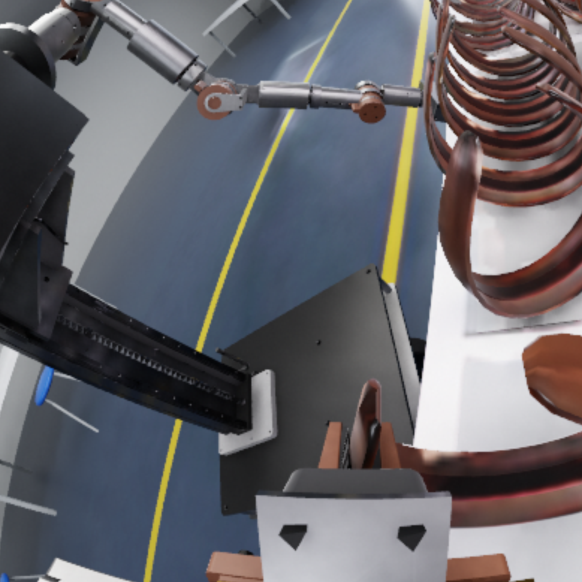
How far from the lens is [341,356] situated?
83.0 cm

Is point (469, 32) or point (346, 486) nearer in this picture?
point (346, 486)

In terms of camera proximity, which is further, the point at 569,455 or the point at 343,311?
the point at 343,311

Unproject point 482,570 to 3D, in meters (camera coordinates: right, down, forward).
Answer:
(0.038, 0.059, 0.063)

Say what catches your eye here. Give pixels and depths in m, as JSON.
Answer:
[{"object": "headband", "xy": [491, 486], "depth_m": 0.177}]

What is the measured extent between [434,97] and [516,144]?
21.31 inches

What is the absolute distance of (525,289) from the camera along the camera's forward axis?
0.24 m

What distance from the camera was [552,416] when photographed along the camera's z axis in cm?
20.5

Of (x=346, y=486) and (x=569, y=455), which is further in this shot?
(x=569, y=455)

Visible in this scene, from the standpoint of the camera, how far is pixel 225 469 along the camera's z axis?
2.996ft

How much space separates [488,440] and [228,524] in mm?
1387

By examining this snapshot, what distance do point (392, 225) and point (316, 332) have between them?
0.73 metres

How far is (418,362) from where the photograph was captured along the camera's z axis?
1015mm

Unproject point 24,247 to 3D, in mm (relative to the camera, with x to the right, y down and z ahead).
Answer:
(-332, -58, 427)

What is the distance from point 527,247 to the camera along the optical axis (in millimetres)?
275

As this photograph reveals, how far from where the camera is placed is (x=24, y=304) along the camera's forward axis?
0.50 meters

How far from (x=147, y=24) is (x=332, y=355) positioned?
30.06 inches

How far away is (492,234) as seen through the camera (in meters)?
0.30
